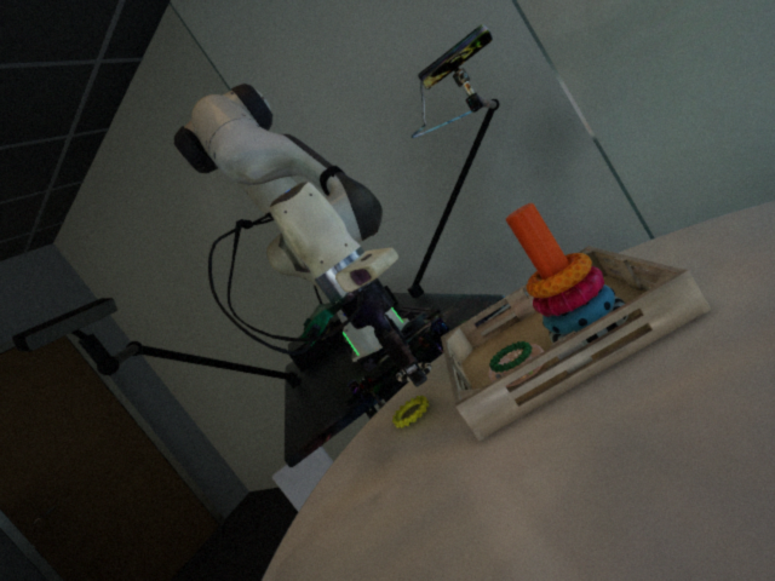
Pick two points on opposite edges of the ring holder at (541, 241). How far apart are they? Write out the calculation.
Actual size ≈ 3.8 cm
Edge pixels: (524, 249), (550, 233)
Size in pixels = √((550 - 524)² + (249 - 233)²) = 31 px
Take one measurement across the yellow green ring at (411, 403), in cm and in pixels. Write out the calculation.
Actual size ≈ 6.6 cm
Edge pixels: (396, 426), (425, 397)
Size in pixels = √((425 - 396)² + (426 - 397)²) = 41 px
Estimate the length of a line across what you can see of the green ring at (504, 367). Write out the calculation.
Actual size ≈ 6.3 cm
Edge pixels: (490, 368), (530, 345)
Size in pixels = √((530 - 490)² + (368 - 345)²) = 46 px
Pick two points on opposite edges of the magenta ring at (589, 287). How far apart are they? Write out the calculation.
Actual size ≈ 8.9 cm
Edge pixels: (539, 312), (602, 277)
Size in pixels = √((602 - 539)² + (312 - 277)²) = 72 px
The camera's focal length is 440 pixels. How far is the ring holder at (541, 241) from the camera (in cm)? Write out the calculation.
Distance from the camera = focal length · actual size / size in pixels = 440 · 3.8 / 31 = 53.9 cm
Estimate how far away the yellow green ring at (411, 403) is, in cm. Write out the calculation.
Distance from the camera = focal length · actual size / size in pixels = 440 · 6.6 / 41 = 70.8 cm
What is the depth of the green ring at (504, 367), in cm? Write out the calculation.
Distance from the camera = focal length · actual size / size in pixels = 440 · 6.3 / 46 = 60.3 cm
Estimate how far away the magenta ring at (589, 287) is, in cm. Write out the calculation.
Distance from the camera = focal length · actual size / size in pixels = 440 · 8.9 / 72 = 54.4 cm
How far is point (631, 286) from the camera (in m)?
0.635
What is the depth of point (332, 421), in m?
0.985
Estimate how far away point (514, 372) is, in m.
0.516
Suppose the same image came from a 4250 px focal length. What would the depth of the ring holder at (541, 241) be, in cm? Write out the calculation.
Distance from the camera = focal length · actual size / size in pixels = 4250 · 3.8 / 31 = 521.0 cm
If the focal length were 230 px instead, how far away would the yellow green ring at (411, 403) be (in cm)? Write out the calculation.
Distance from the camera = focal length · actual size / size in pixels = 230 · 6.6 / 41 = 37.0 cm
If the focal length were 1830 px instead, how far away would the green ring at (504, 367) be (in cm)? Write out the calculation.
Distance from the camera = focal length · actual size / size in pixels = 1830 · 6.3 / 46 = 250.6 cm
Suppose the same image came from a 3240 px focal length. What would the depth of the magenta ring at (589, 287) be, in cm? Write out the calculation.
Distance from the camera = focal length · actual size / size in pixels = 3240 · 8.9 / 72 = 400.5 cm
